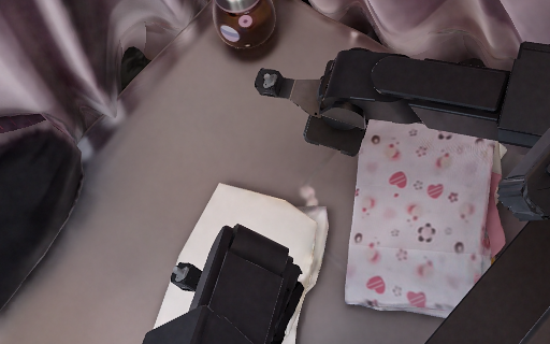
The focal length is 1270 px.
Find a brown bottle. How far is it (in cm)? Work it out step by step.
Location: (260, 22)
Endpoints: (214, 24), (274, 24)
Size in pixels = 274 - 214 = 60 px
Actual size ~ 8.1 cm
Depth = focal length * actual size / size in pixels = 1270 * 8.1 / 60 = 171.4 cm
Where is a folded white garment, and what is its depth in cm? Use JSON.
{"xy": [319, 249], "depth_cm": 159.4}
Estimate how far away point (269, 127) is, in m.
1.686
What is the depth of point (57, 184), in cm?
158.6
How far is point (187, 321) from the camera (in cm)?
112.8
